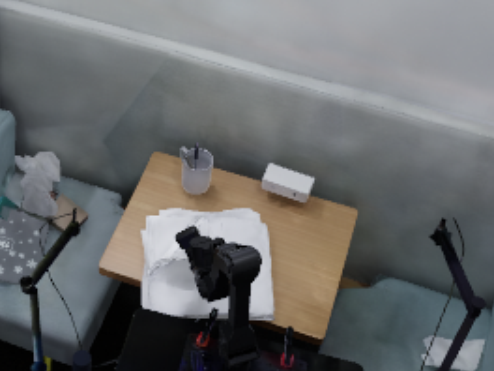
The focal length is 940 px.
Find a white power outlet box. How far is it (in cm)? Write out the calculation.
Location: (281, 184)
Opposite edges: (264, 175), (310, 191)
Apparent size = sqrt((310 - 264)^2 + (191 - 175)^2) = 49 px
Real size: about 14.2 cm
Distance = focal length * real size / apparent size = 940 * 14.2 / 49 = 272.4 cm
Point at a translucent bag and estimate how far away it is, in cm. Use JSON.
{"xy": [36, 182], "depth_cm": 305.9}
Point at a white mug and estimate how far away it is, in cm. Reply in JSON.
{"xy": [189, 178], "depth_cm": 276.4}
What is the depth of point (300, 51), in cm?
267.6
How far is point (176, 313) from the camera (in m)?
2.485
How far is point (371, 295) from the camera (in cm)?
294.3
